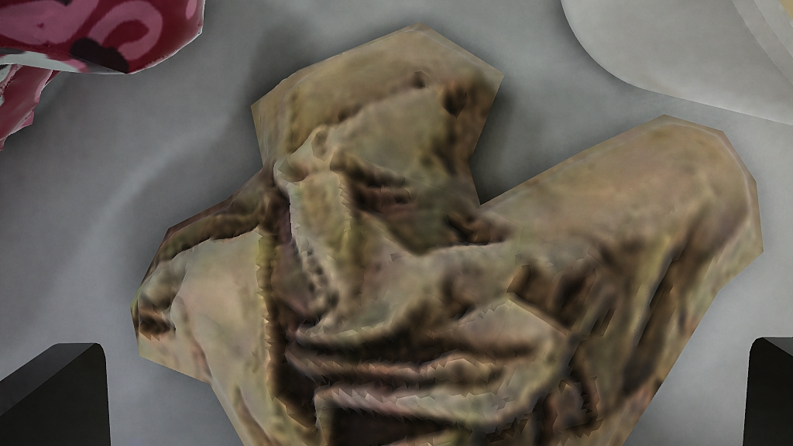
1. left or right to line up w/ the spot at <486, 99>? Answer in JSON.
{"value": "right"}
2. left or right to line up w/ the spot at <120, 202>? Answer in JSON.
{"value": "left"}
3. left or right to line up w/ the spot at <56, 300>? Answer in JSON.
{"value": "left"}
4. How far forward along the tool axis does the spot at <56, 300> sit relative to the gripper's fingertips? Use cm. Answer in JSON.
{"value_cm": 5.5}
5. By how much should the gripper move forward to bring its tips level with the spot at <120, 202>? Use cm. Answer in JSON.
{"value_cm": 5.5}
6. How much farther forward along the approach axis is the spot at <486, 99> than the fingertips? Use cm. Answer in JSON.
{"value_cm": 4.3}
